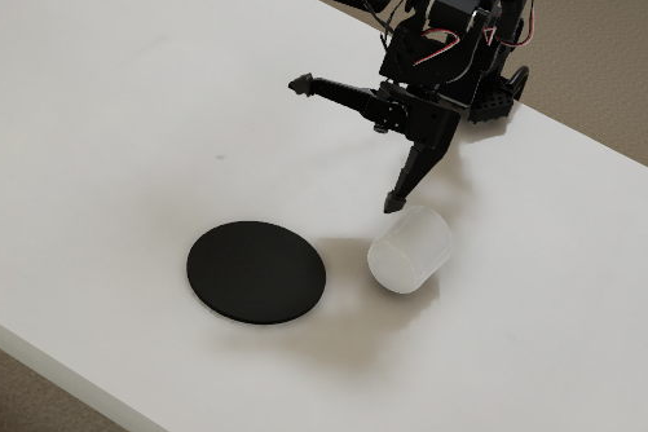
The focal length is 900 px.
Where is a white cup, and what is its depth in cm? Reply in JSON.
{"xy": [421, 236], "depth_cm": 77.6}
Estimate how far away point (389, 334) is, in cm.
77.7
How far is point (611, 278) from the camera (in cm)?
88.5
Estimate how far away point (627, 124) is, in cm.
244.9
